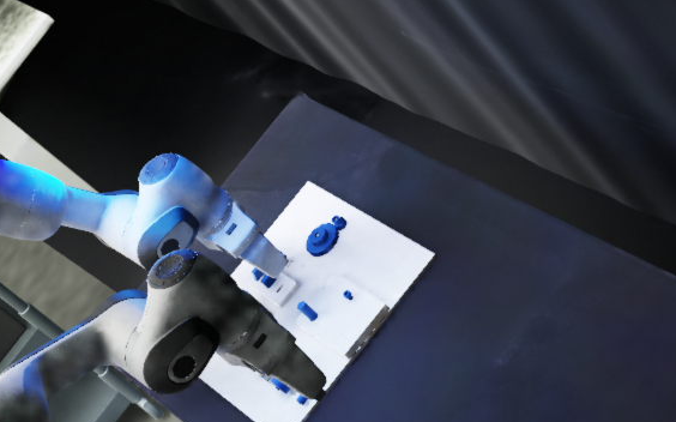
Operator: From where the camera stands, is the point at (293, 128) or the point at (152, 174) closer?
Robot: point at (152, 174)
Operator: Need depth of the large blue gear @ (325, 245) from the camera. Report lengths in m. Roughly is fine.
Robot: 3.2
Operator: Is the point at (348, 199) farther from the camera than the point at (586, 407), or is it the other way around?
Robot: point at (348, 199)
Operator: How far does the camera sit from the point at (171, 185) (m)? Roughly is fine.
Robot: 3.0
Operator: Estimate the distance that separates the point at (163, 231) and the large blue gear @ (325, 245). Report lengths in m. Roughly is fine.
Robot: 0.3
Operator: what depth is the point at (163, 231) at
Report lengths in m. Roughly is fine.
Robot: 3.0
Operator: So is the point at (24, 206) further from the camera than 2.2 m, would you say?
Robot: yes
